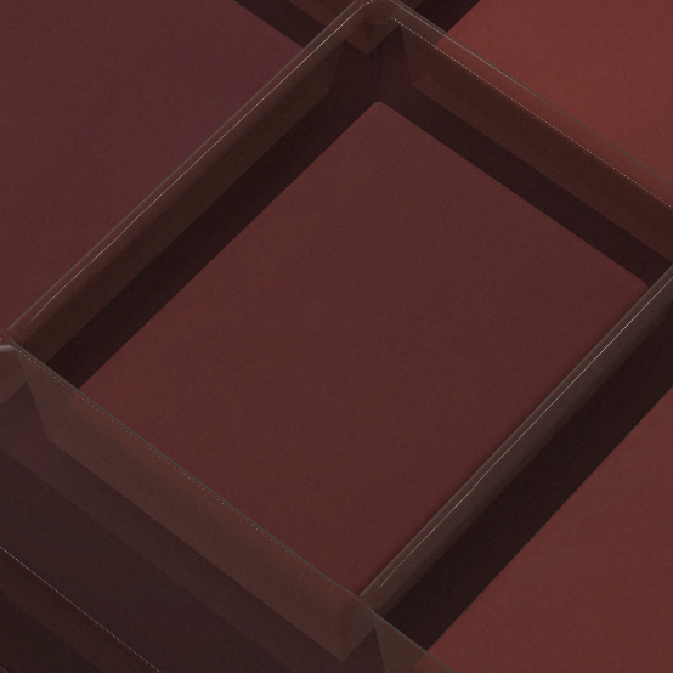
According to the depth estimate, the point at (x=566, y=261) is 58cm from the camera.
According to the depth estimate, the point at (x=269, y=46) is 60cm from the camera.
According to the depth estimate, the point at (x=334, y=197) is 59cm from the camera.
